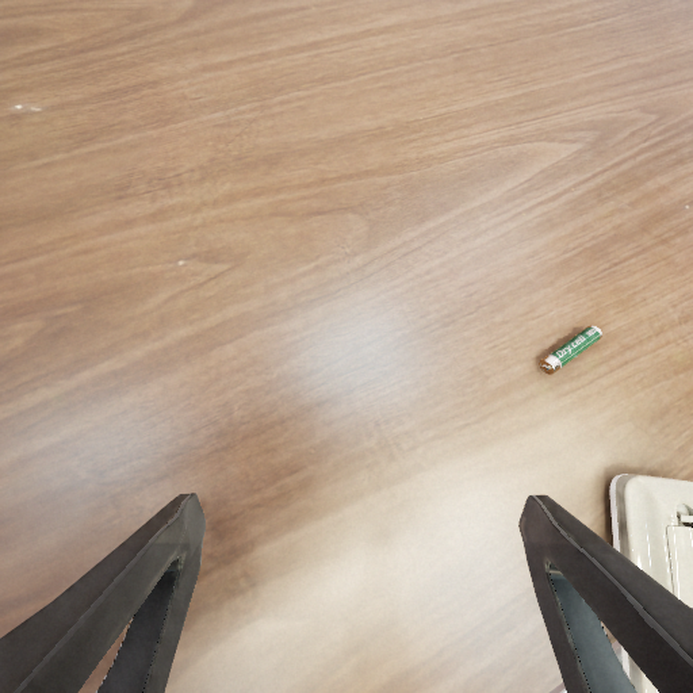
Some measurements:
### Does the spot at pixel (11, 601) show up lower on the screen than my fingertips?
Yes

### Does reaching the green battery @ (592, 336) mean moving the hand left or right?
Right

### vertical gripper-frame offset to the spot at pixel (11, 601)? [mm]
Down by 88mm

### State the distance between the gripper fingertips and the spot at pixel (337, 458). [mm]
95mm

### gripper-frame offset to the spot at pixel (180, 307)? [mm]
Left by 97mm, up by 6mm, forward by 120mm

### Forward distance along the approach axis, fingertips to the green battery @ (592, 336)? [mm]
132mm

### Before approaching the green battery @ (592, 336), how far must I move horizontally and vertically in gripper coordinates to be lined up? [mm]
Right by 142mm, down by 17mm

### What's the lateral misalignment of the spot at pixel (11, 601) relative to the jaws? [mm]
Left by 150mm

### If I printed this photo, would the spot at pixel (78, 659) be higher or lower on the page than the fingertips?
Lower

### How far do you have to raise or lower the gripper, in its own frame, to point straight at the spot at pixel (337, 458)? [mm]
Down by 60mm

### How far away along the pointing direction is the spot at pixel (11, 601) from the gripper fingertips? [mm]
16mm

